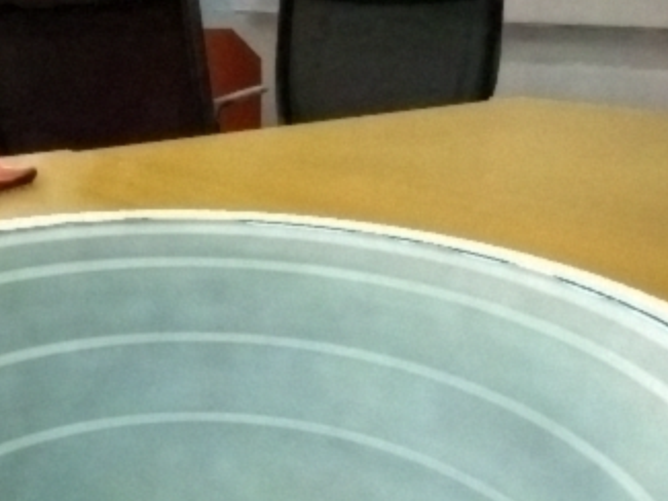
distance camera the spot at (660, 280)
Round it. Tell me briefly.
Roughly 52cm.
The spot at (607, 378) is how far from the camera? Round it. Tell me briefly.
Roughly 10cm.
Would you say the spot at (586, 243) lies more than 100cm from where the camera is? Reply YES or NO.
NO
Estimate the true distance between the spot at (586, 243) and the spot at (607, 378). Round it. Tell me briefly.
Estimated: 50cm.
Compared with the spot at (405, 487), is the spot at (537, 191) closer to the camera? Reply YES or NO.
NO
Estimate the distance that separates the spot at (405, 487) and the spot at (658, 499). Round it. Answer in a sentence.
It comes to 4cm.
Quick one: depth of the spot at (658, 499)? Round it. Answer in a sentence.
It's 9cm away.
